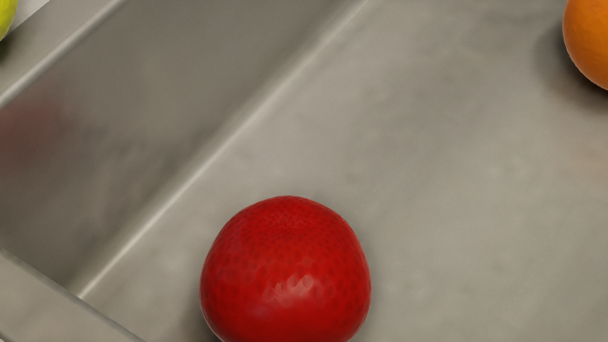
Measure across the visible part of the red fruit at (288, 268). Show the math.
True size: about 4.0 cm
Edges: (202, 268), (369, 268)
Size in pixels = 369 - 202 = 167 px
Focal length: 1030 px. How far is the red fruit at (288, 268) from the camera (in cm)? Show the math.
Distance from the camera = focal length * true size / size in pixels = 1030 * 4.0 / 167 = 24.7 cm
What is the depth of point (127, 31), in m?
0.252
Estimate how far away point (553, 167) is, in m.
0.298
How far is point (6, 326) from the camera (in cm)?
19.0
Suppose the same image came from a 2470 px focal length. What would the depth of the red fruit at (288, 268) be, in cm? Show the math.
Distance from the camera = focal length * true size / size in pixels = 2470 * 4.0 / 167 = 59.2 cm
